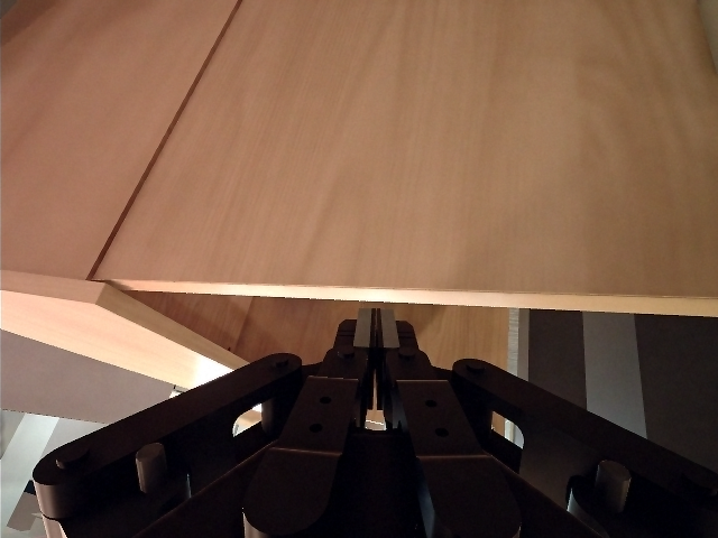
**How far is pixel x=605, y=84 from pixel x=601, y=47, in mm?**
~32 millimeters.

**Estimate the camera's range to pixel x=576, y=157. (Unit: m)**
~0.204 meters.

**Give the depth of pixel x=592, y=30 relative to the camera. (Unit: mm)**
~241 millimeters.

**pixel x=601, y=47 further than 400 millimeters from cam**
Nope.

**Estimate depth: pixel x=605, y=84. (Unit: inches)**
~8.6 inches.

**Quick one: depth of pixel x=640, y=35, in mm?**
~226 millimeters.

